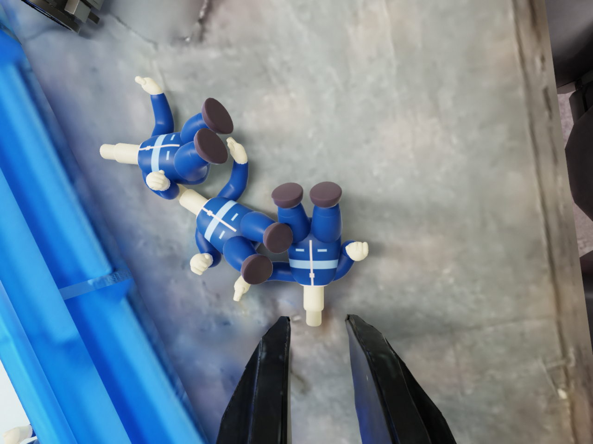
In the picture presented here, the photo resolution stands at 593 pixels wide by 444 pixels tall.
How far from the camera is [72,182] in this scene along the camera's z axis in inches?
5.08

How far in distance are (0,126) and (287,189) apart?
12.1 cm

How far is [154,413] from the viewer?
0.379ft

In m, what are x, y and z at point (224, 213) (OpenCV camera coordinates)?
(-0.029, -0.004, 0.112)

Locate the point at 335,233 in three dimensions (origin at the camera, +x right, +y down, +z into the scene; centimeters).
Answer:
(1.4, 0.4, 10.0)

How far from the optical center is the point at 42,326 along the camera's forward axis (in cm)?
8.1

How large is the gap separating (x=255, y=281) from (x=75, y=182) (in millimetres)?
106

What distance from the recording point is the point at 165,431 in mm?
116

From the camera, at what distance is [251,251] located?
0.324ft

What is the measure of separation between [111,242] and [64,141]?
0.185ft

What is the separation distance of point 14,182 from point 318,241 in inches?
4.74

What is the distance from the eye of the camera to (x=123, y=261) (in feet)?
0.45

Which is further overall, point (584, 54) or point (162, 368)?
point (584, 54)

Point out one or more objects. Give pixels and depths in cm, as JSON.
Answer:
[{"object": "blue figurine", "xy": [331, 259], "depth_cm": 10.8}]

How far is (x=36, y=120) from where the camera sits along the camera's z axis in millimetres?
127

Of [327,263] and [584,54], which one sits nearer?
[327,263]

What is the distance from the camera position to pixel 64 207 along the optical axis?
120 millimetres

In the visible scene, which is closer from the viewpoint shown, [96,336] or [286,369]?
[286,369]
